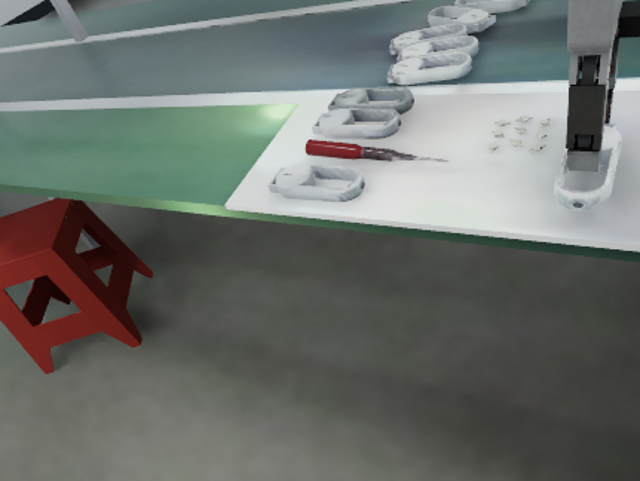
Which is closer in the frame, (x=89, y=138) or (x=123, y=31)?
(x=89, y=138)

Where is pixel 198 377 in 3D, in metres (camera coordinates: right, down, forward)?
(-0.373, 0.420, 1.609)

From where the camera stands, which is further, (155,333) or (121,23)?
(121,23)

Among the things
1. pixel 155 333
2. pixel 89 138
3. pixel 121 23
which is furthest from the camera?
pixel 121 23

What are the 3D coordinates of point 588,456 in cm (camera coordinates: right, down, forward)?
(58.1, 46.7, 113.0)

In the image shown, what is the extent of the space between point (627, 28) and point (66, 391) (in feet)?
5.93

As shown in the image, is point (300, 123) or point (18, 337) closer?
point (300, 123)

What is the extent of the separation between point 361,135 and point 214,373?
101.0 cm

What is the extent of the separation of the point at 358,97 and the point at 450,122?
185mm

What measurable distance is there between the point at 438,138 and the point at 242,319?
1.10 m

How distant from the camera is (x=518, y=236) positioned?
633mm

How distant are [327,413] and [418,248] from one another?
2.056ft

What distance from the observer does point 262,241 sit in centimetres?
199.9

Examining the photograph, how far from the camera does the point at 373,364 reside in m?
1.46

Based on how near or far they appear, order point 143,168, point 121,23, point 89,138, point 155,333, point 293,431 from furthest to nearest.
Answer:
point 121,23 > point 155,333 > point 293,431 > point 89,138 > point 143,168

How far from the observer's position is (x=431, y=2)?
1.26 m

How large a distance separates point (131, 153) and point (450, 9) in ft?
2.50

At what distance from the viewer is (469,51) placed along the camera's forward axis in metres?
0.99

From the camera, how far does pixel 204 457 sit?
1405 millimetres

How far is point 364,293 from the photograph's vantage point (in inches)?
65.25

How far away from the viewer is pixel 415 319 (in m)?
1.52

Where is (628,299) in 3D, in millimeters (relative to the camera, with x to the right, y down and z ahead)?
(811, 154, 1371)

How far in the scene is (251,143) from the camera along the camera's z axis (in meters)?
1.01
